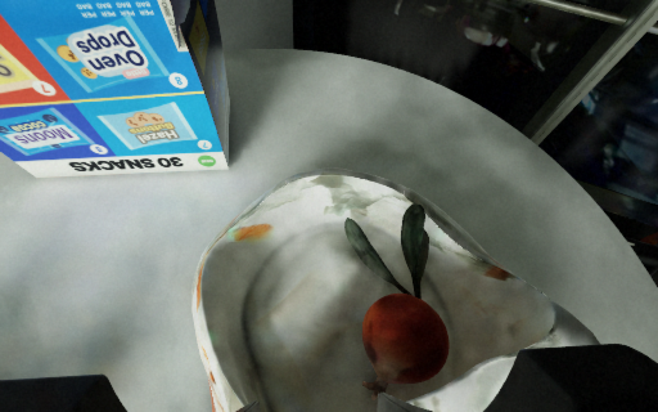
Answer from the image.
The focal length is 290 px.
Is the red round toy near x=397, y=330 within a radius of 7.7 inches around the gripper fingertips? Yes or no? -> yes
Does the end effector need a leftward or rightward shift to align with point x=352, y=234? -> right
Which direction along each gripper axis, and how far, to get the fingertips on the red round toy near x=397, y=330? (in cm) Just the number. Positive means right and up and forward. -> (6.5, -3.2, 8.6)
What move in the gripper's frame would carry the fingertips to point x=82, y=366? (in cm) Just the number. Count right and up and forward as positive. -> (-21.3, -8.6, 12.0)
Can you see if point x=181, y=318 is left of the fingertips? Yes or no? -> yes
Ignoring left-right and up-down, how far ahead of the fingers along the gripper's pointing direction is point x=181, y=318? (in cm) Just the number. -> 15.2
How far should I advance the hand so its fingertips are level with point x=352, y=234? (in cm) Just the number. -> 19.5
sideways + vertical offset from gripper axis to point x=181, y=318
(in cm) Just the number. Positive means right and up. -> (-13.5, -6.3)
